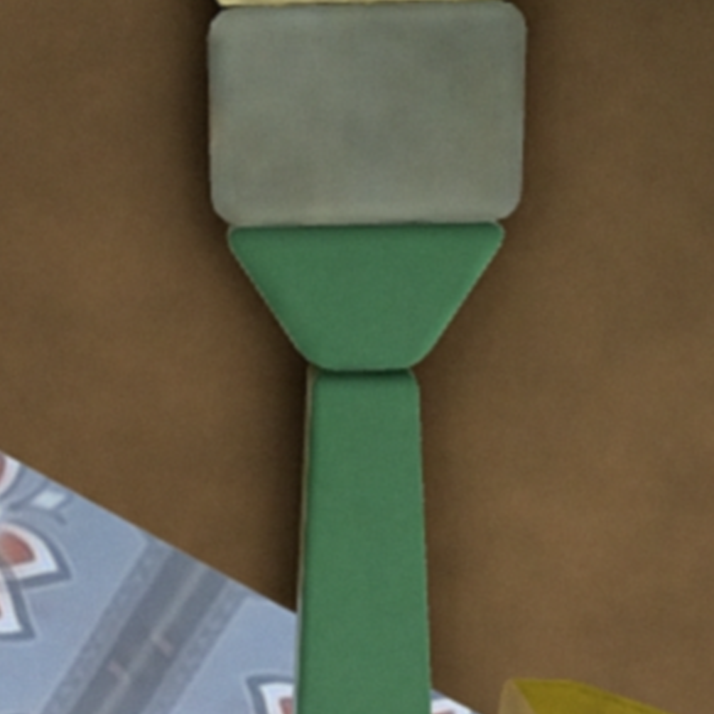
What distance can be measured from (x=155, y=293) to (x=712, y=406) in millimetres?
80

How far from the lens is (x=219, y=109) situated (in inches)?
5.97

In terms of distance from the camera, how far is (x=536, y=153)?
0.17m

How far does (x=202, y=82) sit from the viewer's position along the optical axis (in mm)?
162

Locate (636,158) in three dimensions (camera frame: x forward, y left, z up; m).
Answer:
(0.170, -0.038, 0.027)

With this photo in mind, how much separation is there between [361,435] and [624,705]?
80 millimetres

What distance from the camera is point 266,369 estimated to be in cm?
17.3

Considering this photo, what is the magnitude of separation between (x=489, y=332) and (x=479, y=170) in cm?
2.7

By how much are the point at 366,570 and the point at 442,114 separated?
0.205 feet

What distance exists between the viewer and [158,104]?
0.531ft

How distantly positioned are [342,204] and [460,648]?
0.236ft

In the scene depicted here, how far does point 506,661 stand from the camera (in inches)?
7.38

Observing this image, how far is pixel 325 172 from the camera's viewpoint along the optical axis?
0.15 metres

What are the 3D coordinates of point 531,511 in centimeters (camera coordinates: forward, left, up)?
(18.2, -2.5, -2.2)

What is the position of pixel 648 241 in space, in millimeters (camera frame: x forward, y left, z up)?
(173, -40, 16)

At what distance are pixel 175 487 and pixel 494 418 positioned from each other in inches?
1.85

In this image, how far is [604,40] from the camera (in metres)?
0.17

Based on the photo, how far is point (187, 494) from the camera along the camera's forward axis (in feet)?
0.58
